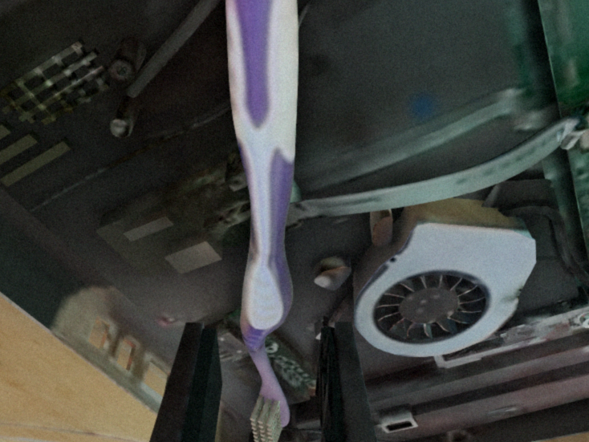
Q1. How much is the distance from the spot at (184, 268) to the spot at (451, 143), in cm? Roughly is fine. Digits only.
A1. 7

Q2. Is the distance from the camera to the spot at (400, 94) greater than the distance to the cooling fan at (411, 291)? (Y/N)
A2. N

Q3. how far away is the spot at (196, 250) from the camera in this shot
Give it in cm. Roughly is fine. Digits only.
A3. 13

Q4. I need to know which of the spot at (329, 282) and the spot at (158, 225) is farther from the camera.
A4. spot at (329, 282)

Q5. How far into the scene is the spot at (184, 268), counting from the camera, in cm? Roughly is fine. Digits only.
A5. 14

